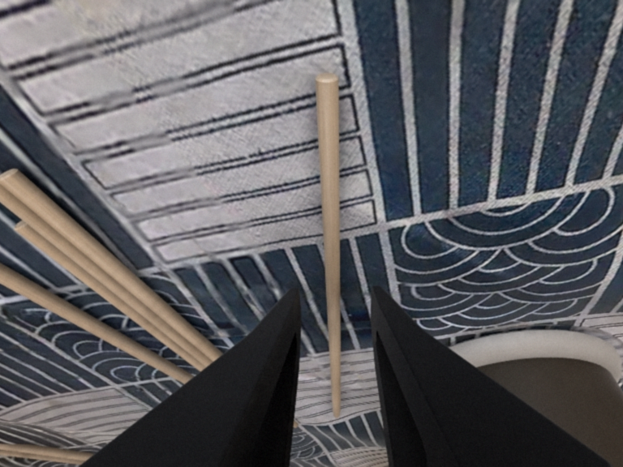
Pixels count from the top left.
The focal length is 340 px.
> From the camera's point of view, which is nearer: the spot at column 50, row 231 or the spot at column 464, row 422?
Closer: the spot at column 464, row 422
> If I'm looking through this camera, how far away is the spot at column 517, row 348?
I'd say 13.8 centimeters.
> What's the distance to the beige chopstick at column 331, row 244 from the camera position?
Roughly 10.4 centimeters from the viewpoint.
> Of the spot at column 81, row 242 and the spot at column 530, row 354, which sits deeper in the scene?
I think the spot at column 530, row 354.
